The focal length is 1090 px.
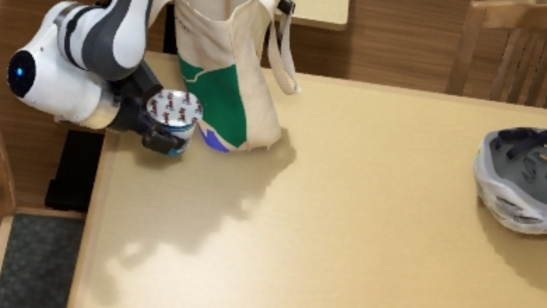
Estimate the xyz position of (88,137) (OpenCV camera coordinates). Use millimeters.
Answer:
(-497, -44, 2963)

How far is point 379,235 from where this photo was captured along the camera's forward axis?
6.497ft

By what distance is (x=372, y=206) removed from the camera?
2.03 metres

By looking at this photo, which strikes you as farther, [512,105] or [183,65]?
[512,105]

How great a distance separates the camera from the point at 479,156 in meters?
2.01

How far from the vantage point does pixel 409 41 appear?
3633 mm

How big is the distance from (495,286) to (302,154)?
0.45m

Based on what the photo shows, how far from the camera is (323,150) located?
6.932ft

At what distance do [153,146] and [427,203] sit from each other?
0.56 metres

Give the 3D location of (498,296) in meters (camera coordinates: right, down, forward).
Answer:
(0.402, 0.254, 1.921)

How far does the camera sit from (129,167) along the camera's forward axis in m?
2.01

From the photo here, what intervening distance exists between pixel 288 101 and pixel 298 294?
1.581 feet

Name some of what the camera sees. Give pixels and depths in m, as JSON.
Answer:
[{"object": "carrier bag", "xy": [220, 3], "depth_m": 2.165}, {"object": "cup", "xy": [171, 102], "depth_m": 1.901}, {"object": "bike helmet", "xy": [509, 175], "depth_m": 2.090}]

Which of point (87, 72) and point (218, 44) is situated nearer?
point (87, 72)

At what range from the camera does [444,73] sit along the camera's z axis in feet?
11.62

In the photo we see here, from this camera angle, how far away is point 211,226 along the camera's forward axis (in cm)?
194.0

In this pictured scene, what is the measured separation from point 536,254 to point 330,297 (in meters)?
0.42

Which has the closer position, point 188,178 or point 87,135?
point 188,178
